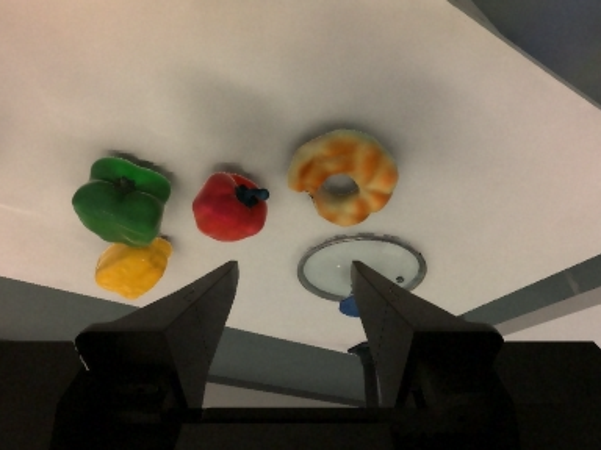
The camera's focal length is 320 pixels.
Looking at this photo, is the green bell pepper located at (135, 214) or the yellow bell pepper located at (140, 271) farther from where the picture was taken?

That's the yellow bell pepper.

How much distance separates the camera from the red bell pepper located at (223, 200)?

264 millimeters from the camera.

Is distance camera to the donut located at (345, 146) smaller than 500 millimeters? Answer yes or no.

Yes

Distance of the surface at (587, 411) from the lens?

Estimated at 74 millimeters.

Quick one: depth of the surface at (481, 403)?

Estimated at 81 millimeters.

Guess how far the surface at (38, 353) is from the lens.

The camera is 88 millimeters from the surface at (38, 353).

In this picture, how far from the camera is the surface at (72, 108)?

It's about 264 millimeters away.

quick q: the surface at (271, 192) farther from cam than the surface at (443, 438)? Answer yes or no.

Yes

